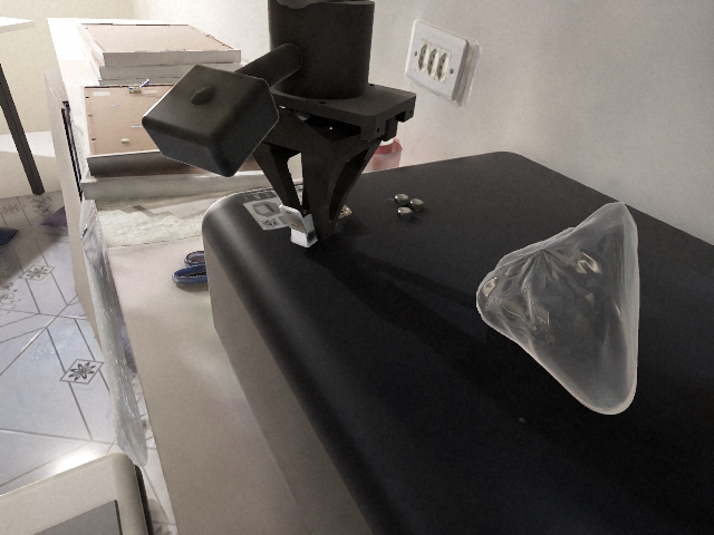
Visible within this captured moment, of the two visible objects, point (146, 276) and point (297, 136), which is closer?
point (297, 136)

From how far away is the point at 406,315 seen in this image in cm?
25.9

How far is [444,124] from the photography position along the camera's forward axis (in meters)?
0.656

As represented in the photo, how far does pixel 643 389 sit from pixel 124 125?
85.3cm

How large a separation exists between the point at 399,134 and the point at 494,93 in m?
0.215

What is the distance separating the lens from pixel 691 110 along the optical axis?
390mm

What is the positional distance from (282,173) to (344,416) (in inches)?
5.90

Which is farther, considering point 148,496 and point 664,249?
point 148,496

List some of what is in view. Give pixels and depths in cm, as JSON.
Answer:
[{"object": "bubble wrap sheet", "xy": [142, 217], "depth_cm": 63.3}, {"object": "crumpled clear bag", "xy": [590, 272], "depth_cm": 20.3}, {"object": "blue handled scissors", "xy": [179, 274], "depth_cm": 53.0}]

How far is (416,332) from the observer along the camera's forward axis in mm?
248

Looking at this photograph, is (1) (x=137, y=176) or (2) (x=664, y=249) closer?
(2) (x=664, y=249)

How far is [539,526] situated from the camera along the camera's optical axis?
0.545 feet

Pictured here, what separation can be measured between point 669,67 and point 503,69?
0.192 metres

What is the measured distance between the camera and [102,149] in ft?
2.259

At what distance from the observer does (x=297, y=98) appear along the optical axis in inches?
9.20

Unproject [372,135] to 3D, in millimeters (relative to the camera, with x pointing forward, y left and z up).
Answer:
(227, -8, 68)

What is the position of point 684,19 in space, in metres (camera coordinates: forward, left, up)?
(0.378, -0.281, 0.213)

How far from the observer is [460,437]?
0.195 meters
